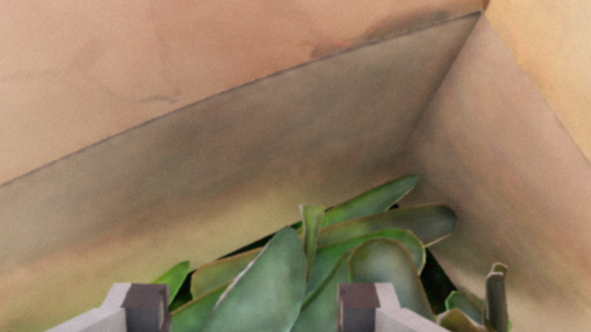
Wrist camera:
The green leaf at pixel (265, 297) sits 19.8 cm from the camera.
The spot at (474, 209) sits 23.4 cm from the camera.
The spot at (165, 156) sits 19.3 cm from the camera.
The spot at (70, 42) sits 15.6 cm from the camera.
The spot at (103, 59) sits 16.1 cm from the camera.
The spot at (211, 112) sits 18.6 cm from the camera.
